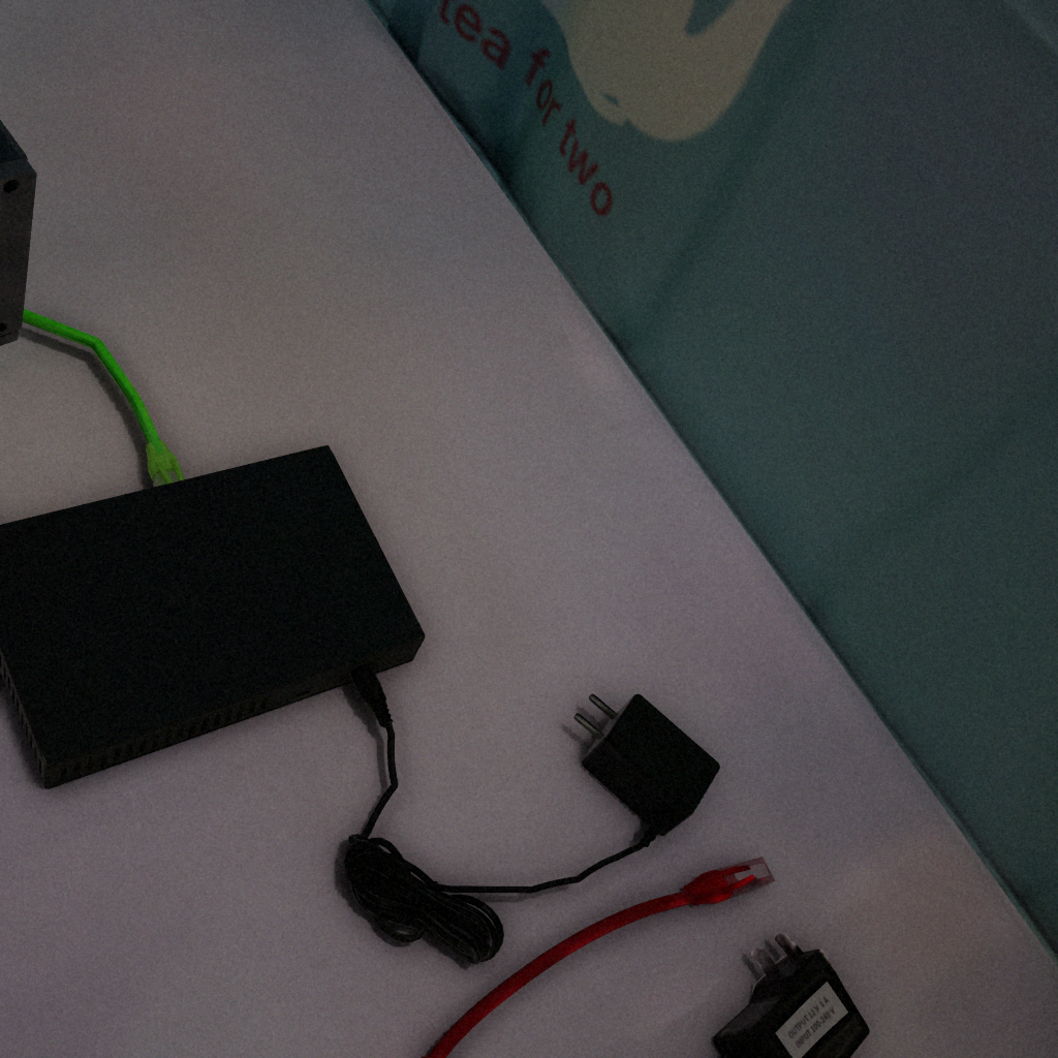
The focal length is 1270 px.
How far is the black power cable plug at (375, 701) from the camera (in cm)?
52.8
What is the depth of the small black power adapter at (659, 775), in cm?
54.2
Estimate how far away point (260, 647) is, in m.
0.507
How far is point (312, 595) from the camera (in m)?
0.526
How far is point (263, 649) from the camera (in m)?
0.507
